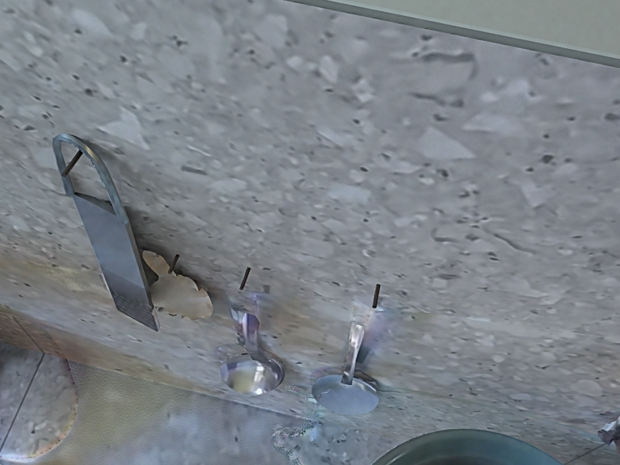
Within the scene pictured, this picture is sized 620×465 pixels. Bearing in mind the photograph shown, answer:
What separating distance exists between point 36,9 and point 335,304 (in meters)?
0.285

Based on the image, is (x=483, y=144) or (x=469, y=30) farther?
(x=483, y=144)

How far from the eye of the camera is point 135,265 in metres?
0.472

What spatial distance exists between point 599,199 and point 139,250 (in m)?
0.315

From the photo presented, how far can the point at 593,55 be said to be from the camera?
0.846 ft

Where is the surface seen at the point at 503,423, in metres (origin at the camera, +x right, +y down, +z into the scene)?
(0.184, 0.181, 0.632)

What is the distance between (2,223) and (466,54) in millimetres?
385

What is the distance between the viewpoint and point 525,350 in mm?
483

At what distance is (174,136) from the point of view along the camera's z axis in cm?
35.6

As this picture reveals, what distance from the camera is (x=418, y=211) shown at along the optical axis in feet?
1.192

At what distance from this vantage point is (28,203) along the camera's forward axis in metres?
0.465

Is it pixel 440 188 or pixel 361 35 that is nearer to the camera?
pixel 361 35

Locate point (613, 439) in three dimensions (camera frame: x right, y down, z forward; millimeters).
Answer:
(245, 167, 537)

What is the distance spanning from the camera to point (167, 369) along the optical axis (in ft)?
2.419

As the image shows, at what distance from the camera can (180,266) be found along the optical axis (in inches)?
19.53

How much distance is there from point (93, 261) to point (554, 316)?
0.344 metres

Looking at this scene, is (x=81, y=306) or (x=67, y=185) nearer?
(x=67, y=185)
